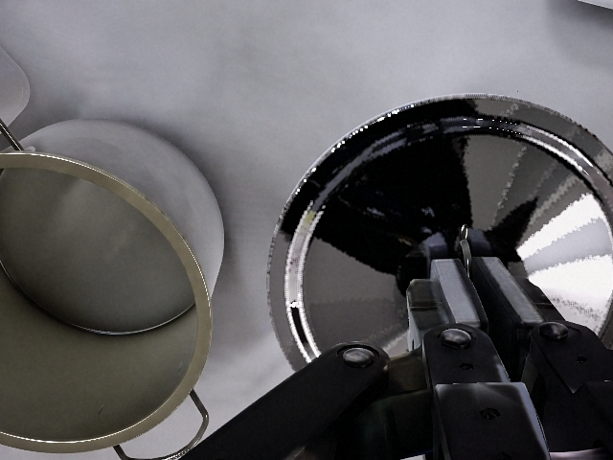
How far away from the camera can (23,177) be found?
248 millimetres

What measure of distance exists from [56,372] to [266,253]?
0.09 metres

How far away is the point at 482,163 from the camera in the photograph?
0.16m

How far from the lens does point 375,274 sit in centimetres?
16.7

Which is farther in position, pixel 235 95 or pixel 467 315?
pixel 235 95

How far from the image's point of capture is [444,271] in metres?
0.15

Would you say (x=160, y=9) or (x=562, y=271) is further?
(x=160, y=9)

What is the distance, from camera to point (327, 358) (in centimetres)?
11.5

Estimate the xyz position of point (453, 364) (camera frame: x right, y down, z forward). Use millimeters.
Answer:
(25, 23, 112)

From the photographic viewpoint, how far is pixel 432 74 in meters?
0.24

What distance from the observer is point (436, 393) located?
9.7 centimetres

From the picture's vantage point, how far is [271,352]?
0.909 ft

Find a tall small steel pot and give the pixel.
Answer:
(70, 367)

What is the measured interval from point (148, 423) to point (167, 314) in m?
0.07

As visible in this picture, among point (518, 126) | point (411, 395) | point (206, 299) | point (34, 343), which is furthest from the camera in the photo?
point (34, 343)

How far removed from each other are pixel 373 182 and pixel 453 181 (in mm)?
20

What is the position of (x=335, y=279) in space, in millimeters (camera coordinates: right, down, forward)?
(8, 13, 170)

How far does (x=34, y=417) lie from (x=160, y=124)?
109 mm
